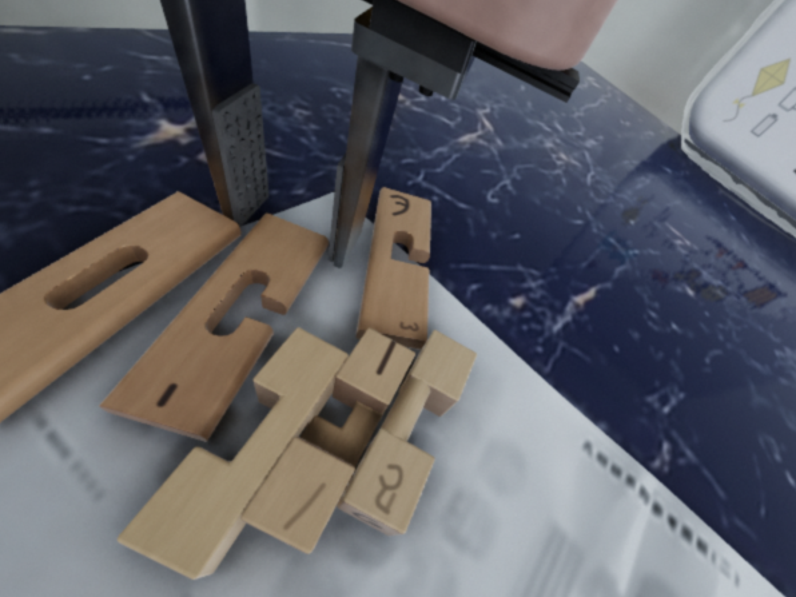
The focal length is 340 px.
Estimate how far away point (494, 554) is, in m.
0.115
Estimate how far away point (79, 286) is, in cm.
11.3
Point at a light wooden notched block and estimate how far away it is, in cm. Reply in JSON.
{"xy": [406, 221], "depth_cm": 17.5}
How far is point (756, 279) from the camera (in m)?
0.301
